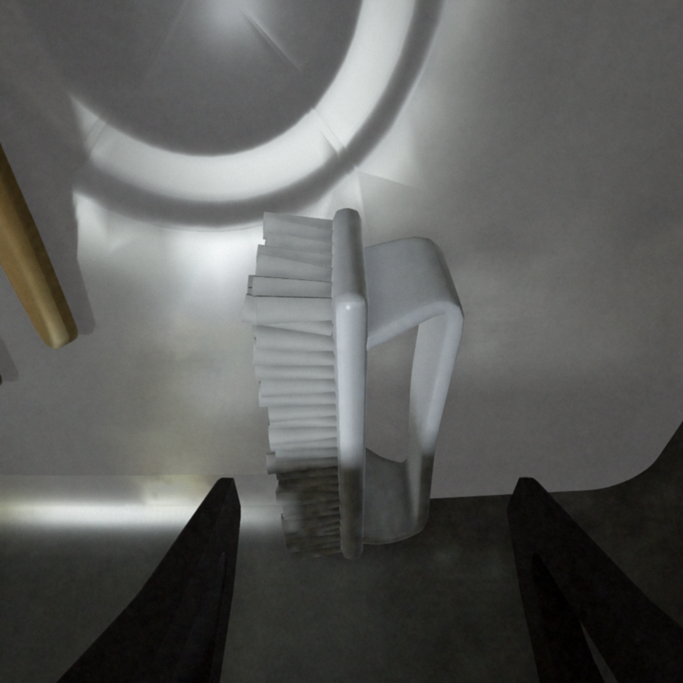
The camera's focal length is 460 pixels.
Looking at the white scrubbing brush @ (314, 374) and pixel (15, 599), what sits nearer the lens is the white scrubbing brush @ (314, 374).
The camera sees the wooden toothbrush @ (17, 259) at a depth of 3.7 inches.
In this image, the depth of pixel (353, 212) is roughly 3.7 inches.
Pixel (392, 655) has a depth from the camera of 5.5 inches.
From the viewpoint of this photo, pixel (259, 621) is 5.8 inches away.
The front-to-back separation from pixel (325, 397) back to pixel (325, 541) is 1.4 inches.
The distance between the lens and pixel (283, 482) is 4.1 inches.
